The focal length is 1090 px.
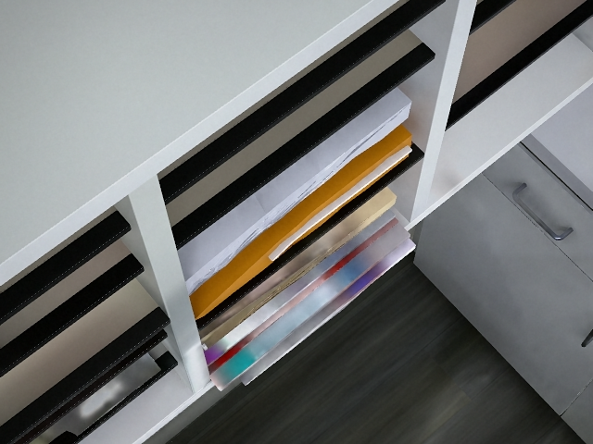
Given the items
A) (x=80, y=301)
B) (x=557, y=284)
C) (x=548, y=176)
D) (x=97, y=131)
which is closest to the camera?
(x=97, y=131)

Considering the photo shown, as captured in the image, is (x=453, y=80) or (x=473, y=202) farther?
(x=473, y=202)

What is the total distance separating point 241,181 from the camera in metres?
0.688

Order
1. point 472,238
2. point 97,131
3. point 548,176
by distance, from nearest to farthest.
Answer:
point 97,131 → point 548,176 → point 472,238

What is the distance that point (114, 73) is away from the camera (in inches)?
22.12

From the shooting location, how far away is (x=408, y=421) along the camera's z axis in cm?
230.6

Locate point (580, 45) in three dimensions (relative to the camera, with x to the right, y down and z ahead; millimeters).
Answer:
(272, -169, 1042)

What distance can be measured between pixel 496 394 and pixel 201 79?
188.6cm

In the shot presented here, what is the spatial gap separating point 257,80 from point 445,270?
1.710 metres

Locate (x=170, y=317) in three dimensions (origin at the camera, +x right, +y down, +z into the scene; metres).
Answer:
(-0.085, 0.064, 0.728)

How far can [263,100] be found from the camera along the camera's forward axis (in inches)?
25.20

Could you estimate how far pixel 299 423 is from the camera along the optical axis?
2306 mm

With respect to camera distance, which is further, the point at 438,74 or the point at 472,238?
the point at 472,238

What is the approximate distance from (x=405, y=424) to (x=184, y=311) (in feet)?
5.372

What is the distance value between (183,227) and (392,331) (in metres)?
1.753

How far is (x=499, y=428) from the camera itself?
229.9 centimetres

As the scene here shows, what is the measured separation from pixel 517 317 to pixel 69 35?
1623 millimetres

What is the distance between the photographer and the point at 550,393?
2.178 meters

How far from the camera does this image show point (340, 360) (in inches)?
93.02

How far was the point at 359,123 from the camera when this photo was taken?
758 millimetres

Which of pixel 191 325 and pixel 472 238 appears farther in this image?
pixel 472 238

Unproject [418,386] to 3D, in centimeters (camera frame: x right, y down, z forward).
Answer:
(26.2, 35.3, 233.8)
